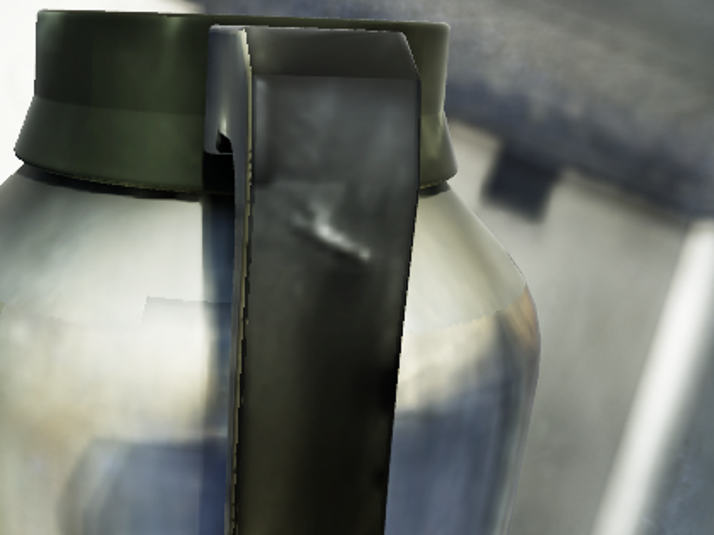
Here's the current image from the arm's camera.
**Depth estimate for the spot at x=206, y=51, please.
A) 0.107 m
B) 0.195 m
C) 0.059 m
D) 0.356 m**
B) 0.195 m

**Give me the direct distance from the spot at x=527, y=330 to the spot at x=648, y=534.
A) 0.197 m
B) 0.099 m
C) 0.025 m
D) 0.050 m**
A) 0.197 m

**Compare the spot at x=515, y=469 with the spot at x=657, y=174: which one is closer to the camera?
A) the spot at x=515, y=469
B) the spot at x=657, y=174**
A) the spot at x=515, y=469

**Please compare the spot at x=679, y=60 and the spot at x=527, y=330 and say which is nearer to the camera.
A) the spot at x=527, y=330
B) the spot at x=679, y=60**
A) the spot at x=527, y=330

